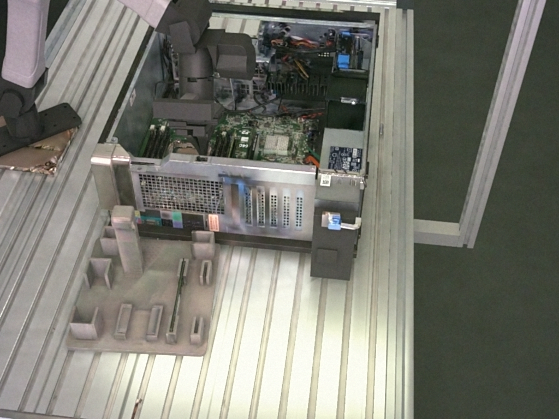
Which object has the greater depth, the grey parts holder tray at (124, 274) or the spot at pixel (501, 363)?
spot at pixel (501, 363)
Which lies at the greater depth: the spot at pixel (395, 4) or the green memory stick at (176, 308)?
spot at pixel (395, 4)
Need to know if the spot at pixel (519, 280) is further from the camera than the spot at pixel (218, 322). Reply YES or NO.
YES.
If you measured from the camera, would the spot at pixel (43, 108) or the spot at pixel (440, 174) be closer?
spot at pixel (43, 108)
